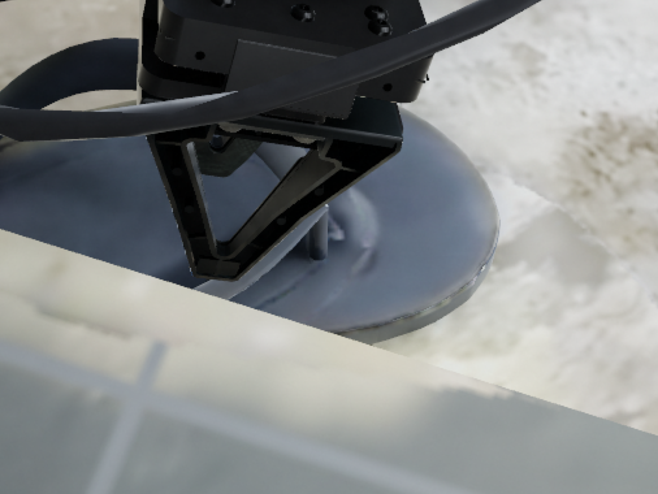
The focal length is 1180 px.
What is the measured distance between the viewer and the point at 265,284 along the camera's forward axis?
409 mm

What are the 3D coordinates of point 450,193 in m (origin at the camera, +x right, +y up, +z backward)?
(0.044, 0.020, -0.430)

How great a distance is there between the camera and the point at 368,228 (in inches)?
16.59

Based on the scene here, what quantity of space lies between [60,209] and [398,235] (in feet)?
0.396

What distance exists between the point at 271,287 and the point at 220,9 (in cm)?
15.7

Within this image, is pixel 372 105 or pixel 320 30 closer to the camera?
pixel 320 30

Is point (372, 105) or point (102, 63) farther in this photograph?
point (102, 63)

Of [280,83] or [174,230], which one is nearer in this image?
[280,83]

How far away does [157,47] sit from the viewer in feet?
0.879

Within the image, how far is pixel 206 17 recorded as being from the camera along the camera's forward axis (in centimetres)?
26.2

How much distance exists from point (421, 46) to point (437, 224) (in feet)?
0.794

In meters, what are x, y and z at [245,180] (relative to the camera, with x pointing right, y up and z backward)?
(-0.031, 0.024, -0.431)

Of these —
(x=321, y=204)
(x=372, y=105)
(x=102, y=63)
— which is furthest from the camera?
(x=102, y=63)

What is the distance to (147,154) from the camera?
437mm

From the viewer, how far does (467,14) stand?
18.1 cm

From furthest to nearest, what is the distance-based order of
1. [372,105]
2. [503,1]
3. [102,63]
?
[102,63]
[372,105]
[503,1]

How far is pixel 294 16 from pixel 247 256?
95 mm

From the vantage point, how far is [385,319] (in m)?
0.403

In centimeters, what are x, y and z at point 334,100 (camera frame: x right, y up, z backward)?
(0.1, 3.5, -27.9)

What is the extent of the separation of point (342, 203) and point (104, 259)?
0.086 meters

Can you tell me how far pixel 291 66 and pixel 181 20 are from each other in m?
0.028

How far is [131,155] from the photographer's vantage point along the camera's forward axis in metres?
0.436

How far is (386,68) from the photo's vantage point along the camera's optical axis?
18.6 cm
